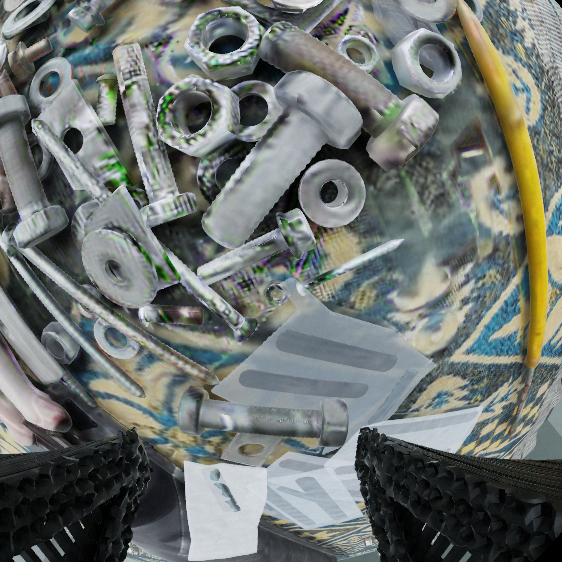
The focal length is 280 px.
Query: how far away is the dark grey bolt located at [236, 415] from the camera in this shot
I need it in cm. Round it.
Result: 8cm
Query: how far away is the large hex bolt located at [235, 213] from the camera in this shot
I need it in cm. Round it.
Result: 5cm
Query: how far away is the yellow stick located at [511, 113] from the camera in this shot
I need it in cm. Round it.
Result: 5cm
Query: how far away is the wide flat washer located at [122, 245] from the camera in this shot
I need it in cm. Round it.
Result: 6cm
